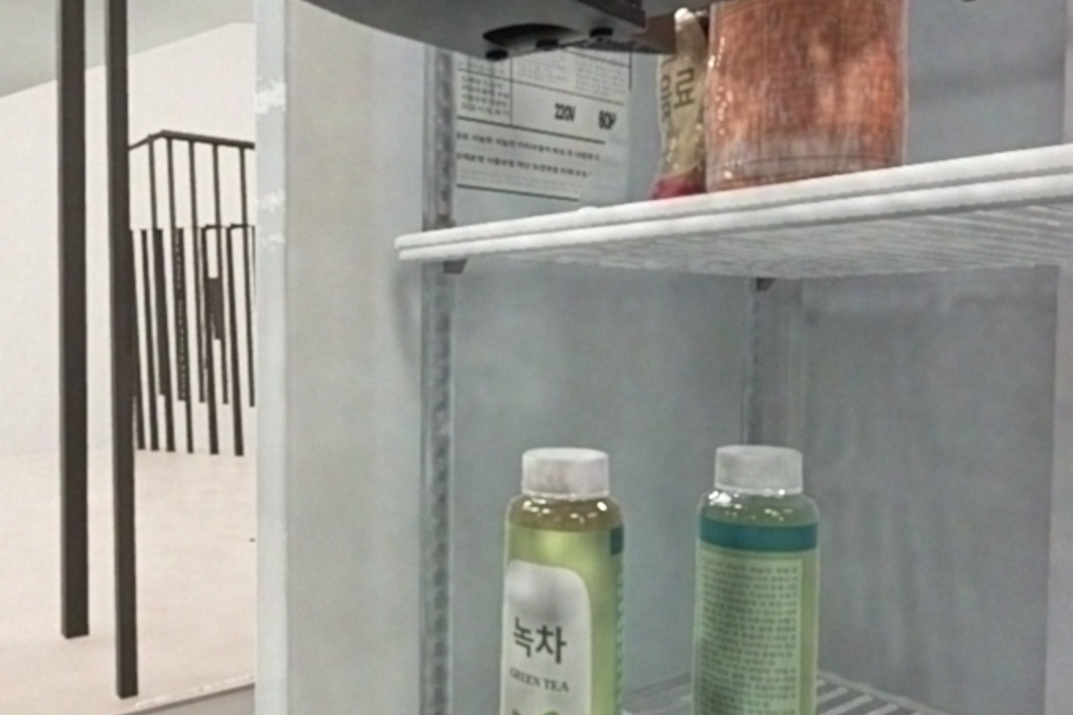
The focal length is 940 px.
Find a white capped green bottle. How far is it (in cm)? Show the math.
Position in the image: (585, 607)
Opposite edges: (502, 655), (623, 655)
Size in pixels = 623 − 502 = 121 px
Physical size ≈ 5.5 cm
Depth = focal length × physical size / size in pixels = 940 × 5.5 / 121 = 42.7 cm
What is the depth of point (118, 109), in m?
1.143
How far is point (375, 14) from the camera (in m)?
0.174
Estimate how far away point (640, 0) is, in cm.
18.9
